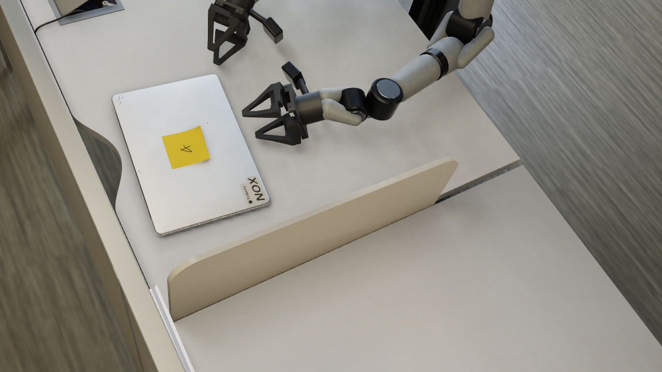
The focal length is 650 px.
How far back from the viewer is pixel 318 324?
44.05 inches

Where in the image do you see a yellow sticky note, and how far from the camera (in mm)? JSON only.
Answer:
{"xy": [185, 143], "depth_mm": 1246}

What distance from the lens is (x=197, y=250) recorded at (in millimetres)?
1157

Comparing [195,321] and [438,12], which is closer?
[195,321]

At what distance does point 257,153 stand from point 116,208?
28.8 cm

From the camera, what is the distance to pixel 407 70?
1256mm

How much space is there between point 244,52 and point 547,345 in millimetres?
859

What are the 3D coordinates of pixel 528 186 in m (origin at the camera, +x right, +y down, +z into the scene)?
(0.413, 0.001, 1.349)

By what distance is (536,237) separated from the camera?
50.68 inches

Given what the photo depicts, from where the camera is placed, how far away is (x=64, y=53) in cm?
132.6

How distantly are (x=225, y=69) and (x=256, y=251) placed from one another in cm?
51.9

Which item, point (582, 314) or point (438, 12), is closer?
point (582, 314)

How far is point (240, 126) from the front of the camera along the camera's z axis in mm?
1310

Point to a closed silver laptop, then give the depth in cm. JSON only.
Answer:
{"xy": [228, 168], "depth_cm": 123.7}

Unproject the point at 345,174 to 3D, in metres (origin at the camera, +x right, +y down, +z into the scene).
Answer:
(0.029, -0.022, 1.295)

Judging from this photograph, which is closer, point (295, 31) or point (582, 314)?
point (582, 314)

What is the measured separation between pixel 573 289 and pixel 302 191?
21.86 inches

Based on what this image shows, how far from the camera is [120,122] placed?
1248mm

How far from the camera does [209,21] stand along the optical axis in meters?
1.264
